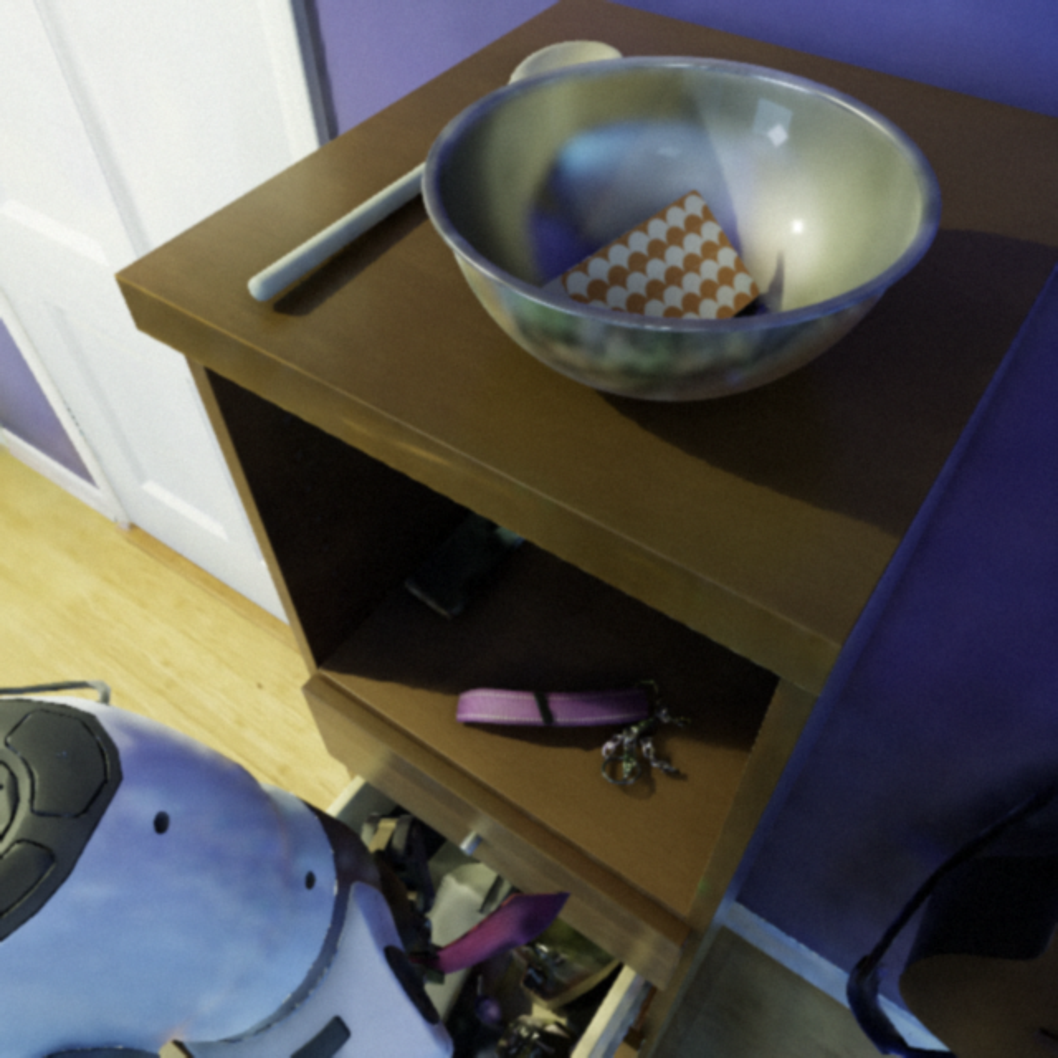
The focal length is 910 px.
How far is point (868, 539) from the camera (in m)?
0.33
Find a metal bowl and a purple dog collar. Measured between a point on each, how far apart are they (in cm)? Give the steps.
Metal bowl: at (599, 147), depth ~ 41.9 cm
Purple dog collar: at (483, 700), depth ~ 68.2 cm
Gap in the image plane ~ 31.2 cm
Depth gap = 68.2 - 41.9 = 26.3 cm
Distance = sqrt(gap in the image plane**2 + depth gap**2) = sqrt(31.2**2 + 26.3**2) = 40.8 cm
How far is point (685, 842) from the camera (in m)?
0.64
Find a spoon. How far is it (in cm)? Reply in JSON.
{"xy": [298, 258], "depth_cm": 41.7}
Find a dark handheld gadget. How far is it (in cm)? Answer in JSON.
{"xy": [458, 579], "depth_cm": 76.6}
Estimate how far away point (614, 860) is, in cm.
62.9
